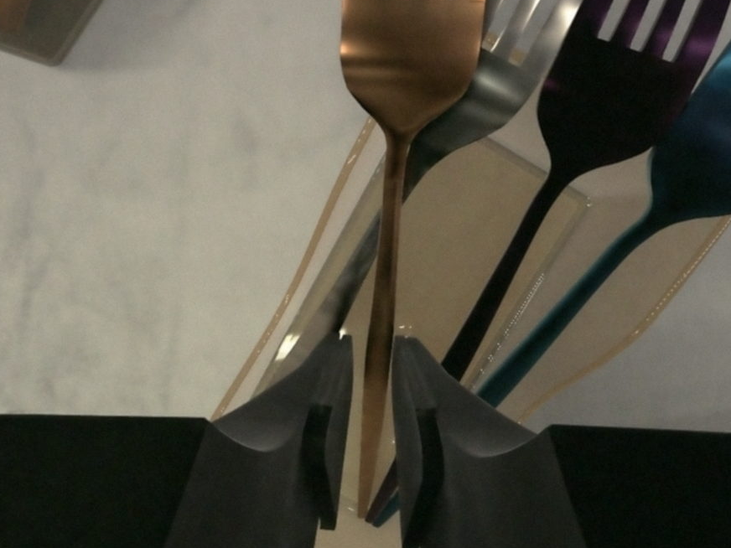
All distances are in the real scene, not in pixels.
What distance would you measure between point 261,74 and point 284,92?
0.010m

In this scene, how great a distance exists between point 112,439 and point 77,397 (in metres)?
0.181

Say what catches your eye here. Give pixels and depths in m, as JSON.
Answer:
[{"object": "dark purple fork", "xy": [584, 110], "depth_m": 0.089}, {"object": "silver fork", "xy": [494, 110], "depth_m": 0.093}, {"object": "copper fork", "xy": [430, 41], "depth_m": 0.083}]

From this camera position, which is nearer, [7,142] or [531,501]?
[531,501]

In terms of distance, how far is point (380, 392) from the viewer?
144 mm

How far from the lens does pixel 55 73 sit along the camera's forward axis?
0.159 metres

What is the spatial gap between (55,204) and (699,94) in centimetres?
19.7

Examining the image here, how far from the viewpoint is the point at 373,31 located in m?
0.082

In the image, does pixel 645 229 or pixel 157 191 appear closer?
pixel 645 229

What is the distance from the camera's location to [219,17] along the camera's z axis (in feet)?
0.503

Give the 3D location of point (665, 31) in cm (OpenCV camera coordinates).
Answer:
(5.6, -4.5, 8.2)

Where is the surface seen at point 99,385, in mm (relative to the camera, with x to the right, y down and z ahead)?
(-106, 44, 182)

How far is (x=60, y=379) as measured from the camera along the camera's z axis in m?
0.182

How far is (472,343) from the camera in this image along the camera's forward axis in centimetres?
13.1

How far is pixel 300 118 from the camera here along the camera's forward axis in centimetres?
15.9

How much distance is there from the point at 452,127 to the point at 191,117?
0.105 m

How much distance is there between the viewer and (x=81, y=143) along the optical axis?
16.3 centimetres

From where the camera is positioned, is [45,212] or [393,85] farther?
[45,212]
